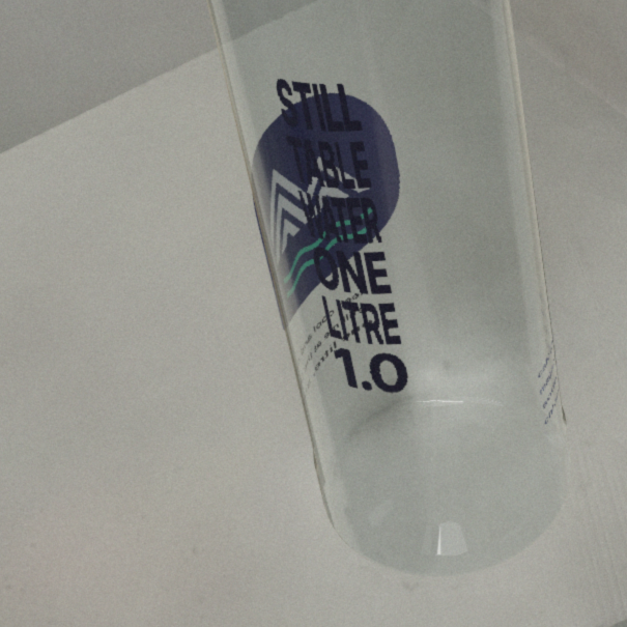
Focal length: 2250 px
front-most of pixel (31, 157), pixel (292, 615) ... pixel (292, 615)
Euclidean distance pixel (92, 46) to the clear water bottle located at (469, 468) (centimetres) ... 41.3
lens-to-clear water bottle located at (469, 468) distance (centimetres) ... 60.0
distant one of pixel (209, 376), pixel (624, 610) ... pixel (209, 376)
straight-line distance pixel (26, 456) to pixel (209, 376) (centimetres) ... 6.2
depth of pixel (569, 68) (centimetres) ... 78.8
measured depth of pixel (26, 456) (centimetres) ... 69.6
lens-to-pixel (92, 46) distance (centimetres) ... 95.8
